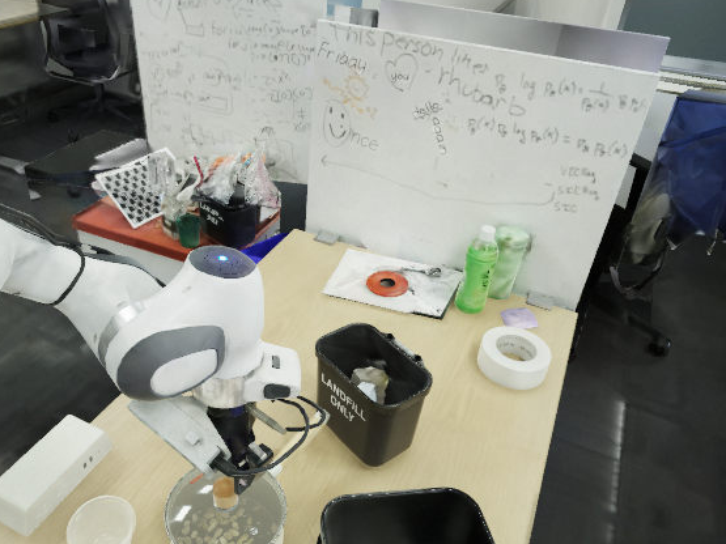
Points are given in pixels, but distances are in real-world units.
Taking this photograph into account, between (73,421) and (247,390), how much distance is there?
1.530ft

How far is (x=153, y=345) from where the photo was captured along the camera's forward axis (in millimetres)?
566

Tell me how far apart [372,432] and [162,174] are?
1240 millimetres

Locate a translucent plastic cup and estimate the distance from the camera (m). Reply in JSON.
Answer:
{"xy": [111, 531], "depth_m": 0.889}

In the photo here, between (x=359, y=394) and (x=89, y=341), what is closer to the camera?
(x=89, y=341)

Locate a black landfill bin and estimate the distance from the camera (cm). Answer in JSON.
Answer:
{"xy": [404, 372], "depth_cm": 105.9}

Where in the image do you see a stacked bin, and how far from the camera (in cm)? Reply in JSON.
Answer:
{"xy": [363, 538], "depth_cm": 79.2}

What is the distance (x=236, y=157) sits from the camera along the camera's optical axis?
74.09 inches

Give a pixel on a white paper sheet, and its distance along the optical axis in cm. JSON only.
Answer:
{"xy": [429, 292], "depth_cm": 147.2}

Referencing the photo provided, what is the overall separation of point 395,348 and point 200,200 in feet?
3.225

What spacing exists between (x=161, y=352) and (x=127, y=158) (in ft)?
6.410

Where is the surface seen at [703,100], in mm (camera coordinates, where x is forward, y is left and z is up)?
(1922, -996, 507)

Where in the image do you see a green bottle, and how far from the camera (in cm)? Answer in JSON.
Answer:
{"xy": [476, 254], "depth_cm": 134.0}

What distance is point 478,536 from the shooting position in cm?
75.0

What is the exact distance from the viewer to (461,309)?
1.424m

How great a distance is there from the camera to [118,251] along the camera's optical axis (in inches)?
77.59

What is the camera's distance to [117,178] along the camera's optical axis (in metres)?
1.916

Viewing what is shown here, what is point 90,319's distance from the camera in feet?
1.977

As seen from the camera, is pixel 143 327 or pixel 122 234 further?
pixel 122 234

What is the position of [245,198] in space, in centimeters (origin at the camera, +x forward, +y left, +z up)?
(182.4, 35.0, 22.0)

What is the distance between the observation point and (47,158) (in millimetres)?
2252

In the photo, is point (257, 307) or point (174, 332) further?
point (257, 307)
